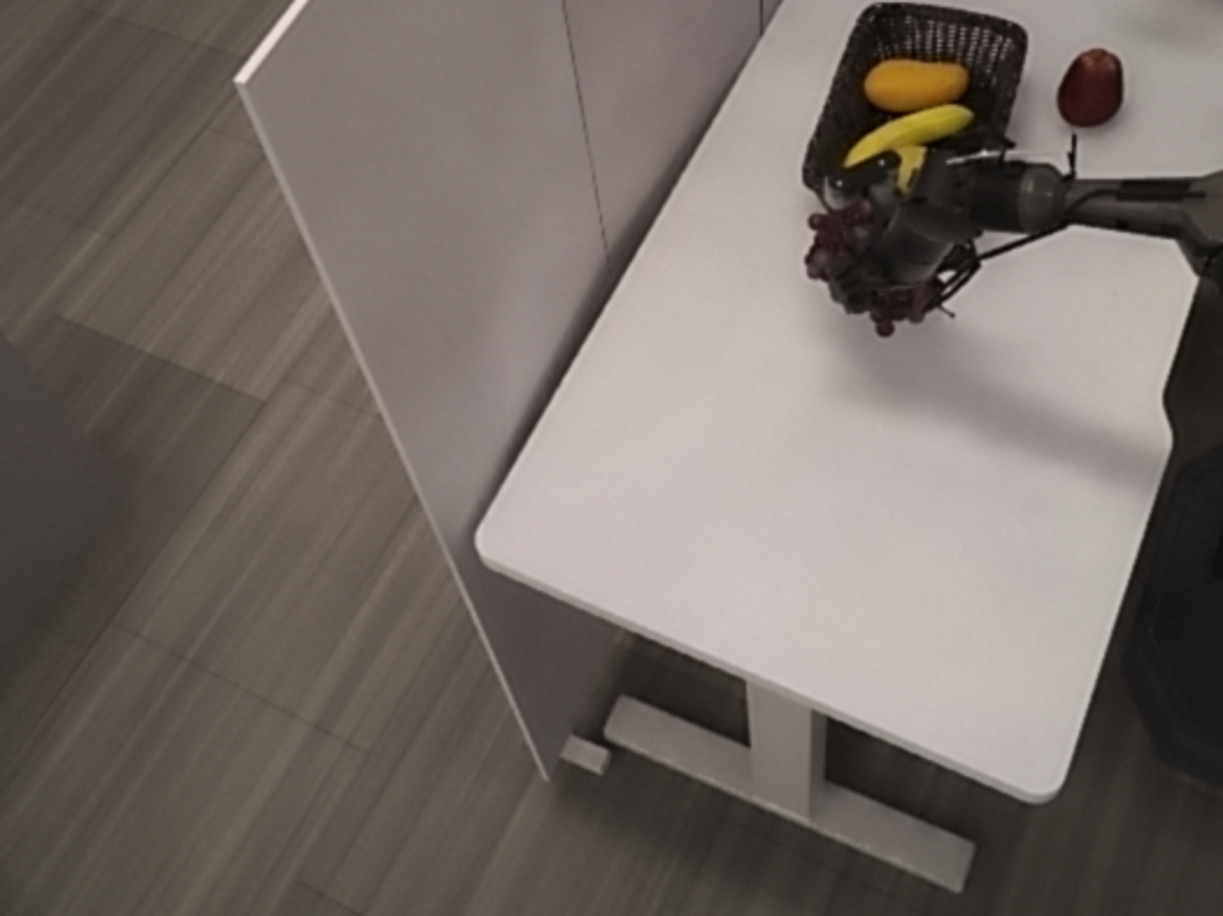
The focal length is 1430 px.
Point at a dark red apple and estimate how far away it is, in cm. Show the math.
Position in the image: (1089, 105)
Edges: (1089, 51), (1089, 127)
Span in pixels = 127 − 51 = 76 px
Real span ≈ 8.5 cm
Distance = focal length × real span ÷ span in pixels = 1430 × 8.5 ÷ 76 = 159.9 cm
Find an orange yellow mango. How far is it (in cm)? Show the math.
Position in the image: (921, 89)
Edges: (864, 86), (966, 86)
Span in pixels = 966 − 864 = 102 px
Real span ≈ 11.7 cm
Distance = focal length × real span ÷ span in pixels = 1430 × 11.7 ÷ 102 = 164.0 cm
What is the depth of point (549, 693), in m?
1.891
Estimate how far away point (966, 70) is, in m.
1.705
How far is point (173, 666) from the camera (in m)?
2.224
